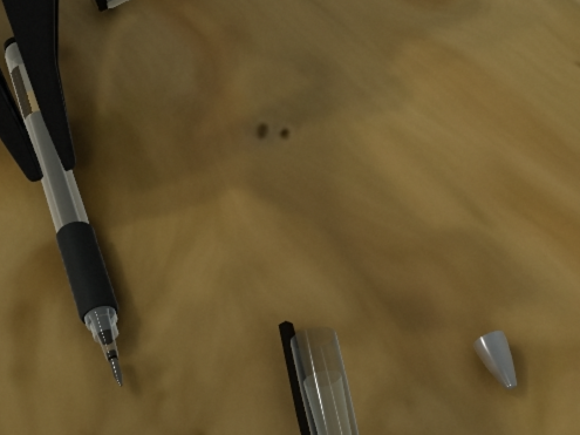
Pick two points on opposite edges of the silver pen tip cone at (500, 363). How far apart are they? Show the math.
Actual size ≈ 1.5 cm
Edges: (486, 334), (512, 388)
Size in pixels = √((512 - 486)² + (388 - 334)²) = 60 px
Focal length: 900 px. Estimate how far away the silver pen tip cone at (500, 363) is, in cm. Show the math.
Depth = focal length · actual size / size in pixels = 900 · 1.5 / 60 = 22.5 cm
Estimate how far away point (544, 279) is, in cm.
25.7
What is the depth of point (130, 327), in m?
0.251
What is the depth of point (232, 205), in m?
0.274
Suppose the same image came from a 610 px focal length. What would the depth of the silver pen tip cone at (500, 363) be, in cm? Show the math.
Depth = focal length · actual size / size in pixels = 610 · 1.5 / 60 = 15.2 cm
